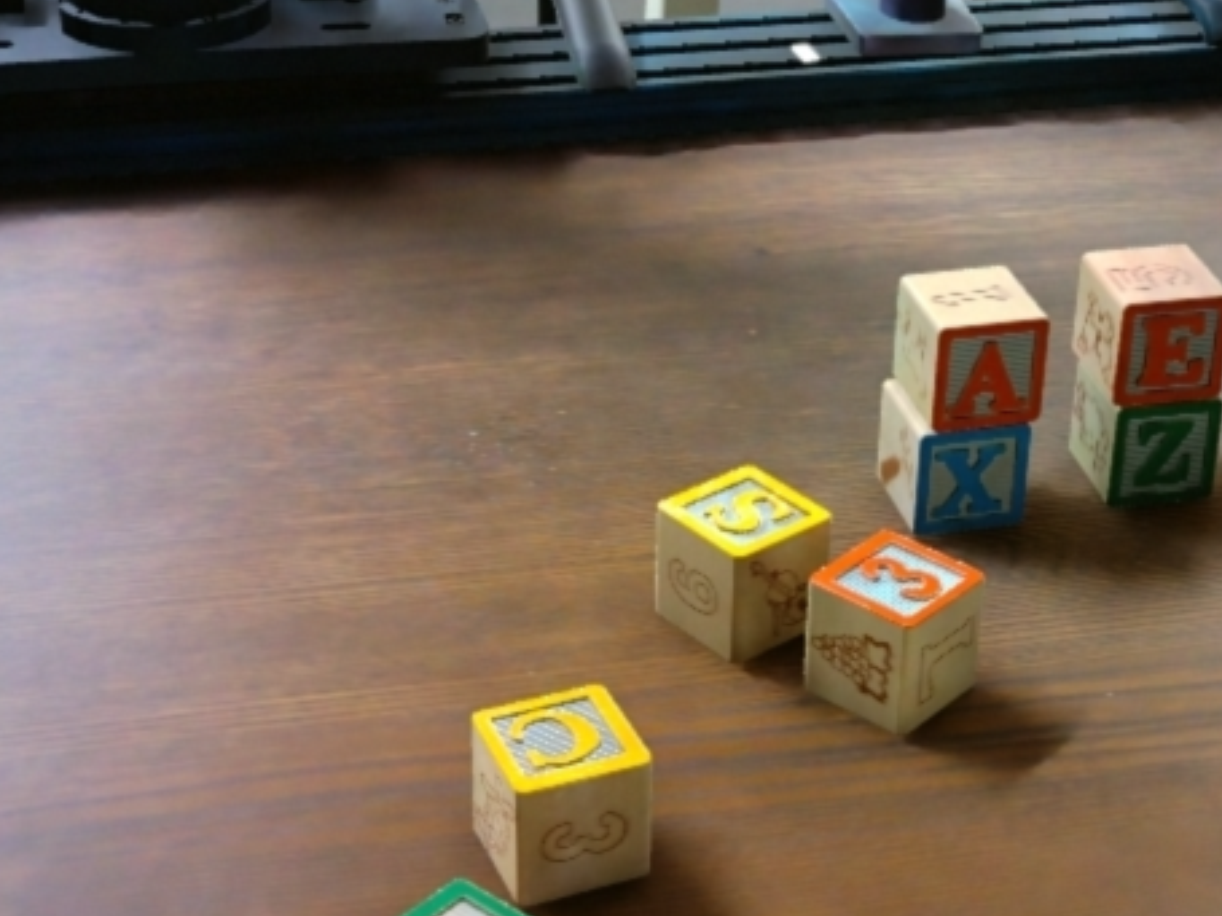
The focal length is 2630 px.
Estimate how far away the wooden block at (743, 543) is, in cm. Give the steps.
Physical size ≈ 4.9 cm
Endpoints: (738, 663), (747, 468)
Apparent size = √((747 - 738)² + (663 - 468)²) = 195 px
Distance from the camera = focal length × physical size / apparent size = 2630 × 4.9 / 195 = 66.1 cm
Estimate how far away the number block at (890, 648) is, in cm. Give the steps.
Physical size ≈ 4.5 cm
Endpoints: (883, 727), (901, 537)
Apparent size = √((901 - 883)² + (727 - 537)²) = 191 px
Distance from the camera = focal length × physical size / apparent size = 2630 × 4.5 / 191 = 62.0 cm
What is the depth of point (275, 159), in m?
0.851
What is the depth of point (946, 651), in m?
0.598
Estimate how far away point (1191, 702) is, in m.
0.614
